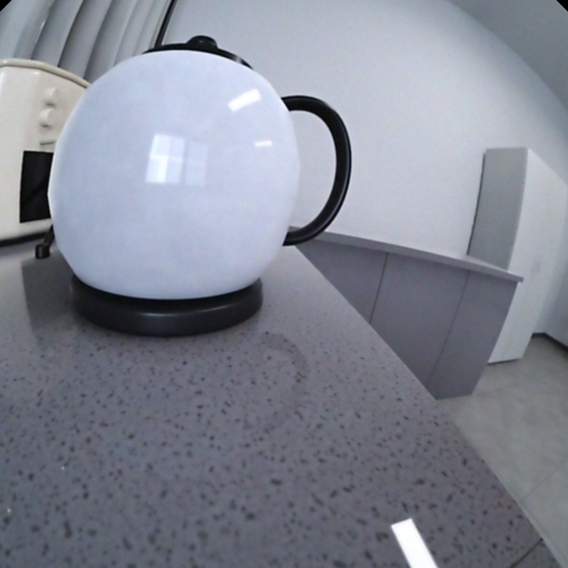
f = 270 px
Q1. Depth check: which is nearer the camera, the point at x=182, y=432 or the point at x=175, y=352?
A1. point at x=182, y=432

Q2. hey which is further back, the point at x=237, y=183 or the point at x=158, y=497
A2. point at x=237, y=183

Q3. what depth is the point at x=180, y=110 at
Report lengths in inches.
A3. 3.6

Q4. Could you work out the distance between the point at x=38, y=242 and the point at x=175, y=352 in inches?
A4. 13.3

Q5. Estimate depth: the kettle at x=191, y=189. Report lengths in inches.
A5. 4.0

